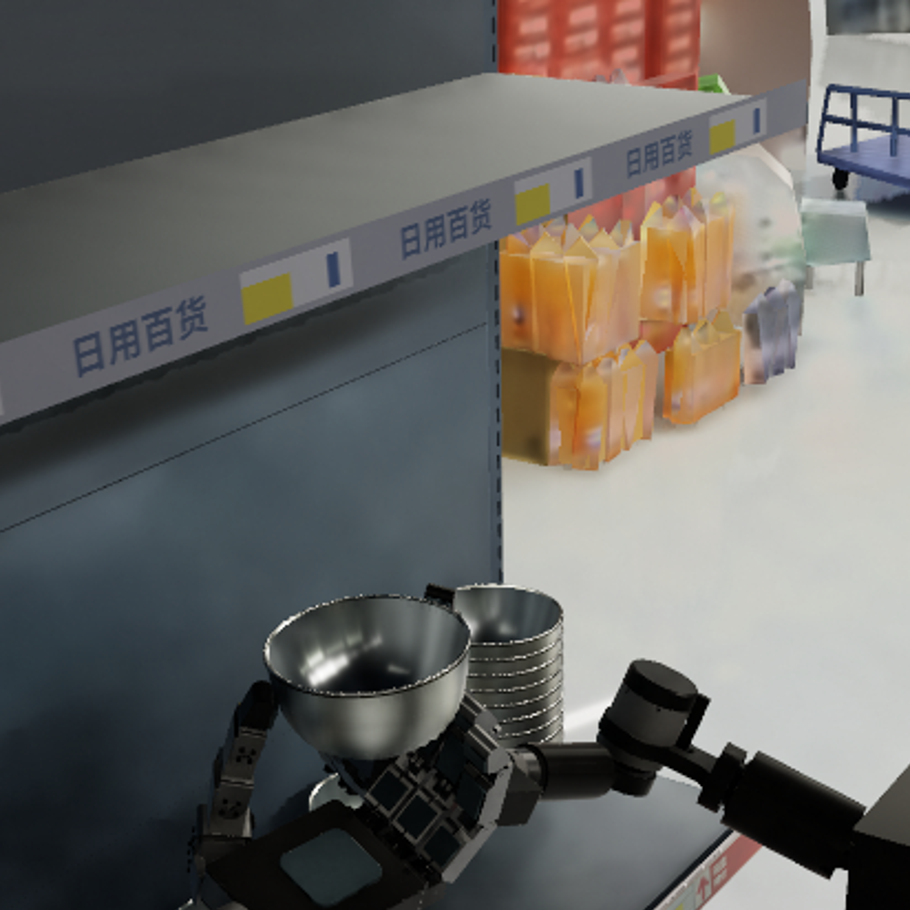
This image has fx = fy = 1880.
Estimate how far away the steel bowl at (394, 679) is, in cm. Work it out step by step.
Real size ≈ 13.0 cm
Opposite edges: (270, 676), (465, 676)
Apparent size = 465 − 270 = 195 px
Depth = focal length × real size ÷ apparent size = 1880 × 13.0 ÷ 195 = 125.3 cm
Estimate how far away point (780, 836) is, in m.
1.610
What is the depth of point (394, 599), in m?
1.336
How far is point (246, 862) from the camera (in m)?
1.303
